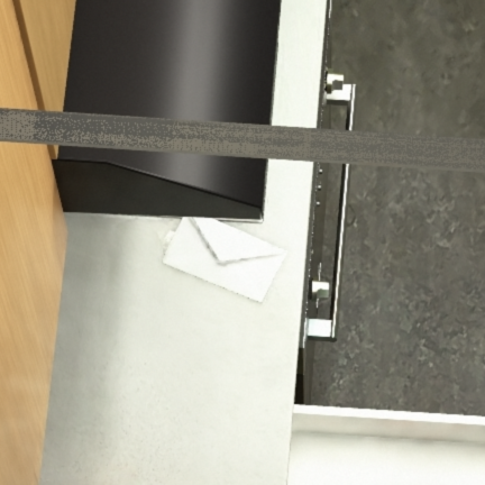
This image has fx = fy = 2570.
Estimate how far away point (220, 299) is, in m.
3.78
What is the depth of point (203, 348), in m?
3.75
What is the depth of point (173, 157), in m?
3.12
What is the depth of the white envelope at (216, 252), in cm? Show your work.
Real span ≈ 17.3 cm
Edges: (168, 232), (274, 277)
Span in pixels = √((274 - 168)² + (277 - 232)²) = 115 px
Depth = focal length · real span / span in pixels = 2570 · 17.3 / 115 = 386.6 cm
